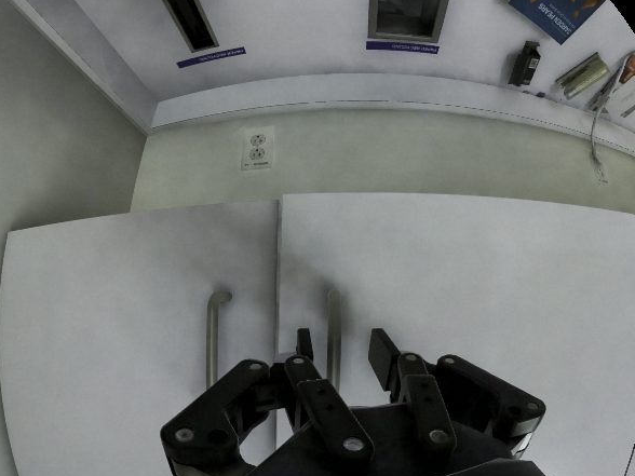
> Distance of the point at (424, 198) from the gripper fingertips, in inches? Roughly is fine. Use a full sentence.
From the end effector fingertips to the point at (424, 198) it is 5 inches.
> Distance of the point at (42, 435) from the gripper fingertips, in inches? Roughly is fine. Use a full sentence.
From the end effector fingertips to the point at (42, 435) it is 16 inches.
> Distance of the point at (105, 458) from the gripper fingertips, in inches? Roughly is fine. Use a full sentence.
From the end effector fingertips to the point at (105, 458) it is 11 inches.
